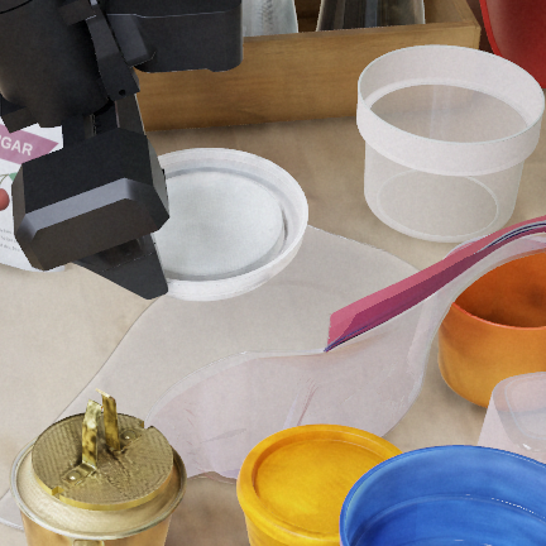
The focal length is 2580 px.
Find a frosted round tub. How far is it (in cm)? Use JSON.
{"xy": [453, 134], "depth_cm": 135.8}
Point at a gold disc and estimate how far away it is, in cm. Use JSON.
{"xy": [119, 477], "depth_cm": 104.8}
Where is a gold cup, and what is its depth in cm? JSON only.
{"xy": [142, 537], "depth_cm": 105.2}
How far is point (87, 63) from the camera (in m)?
1.080
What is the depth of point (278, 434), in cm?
113.0
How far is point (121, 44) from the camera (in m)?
1.073
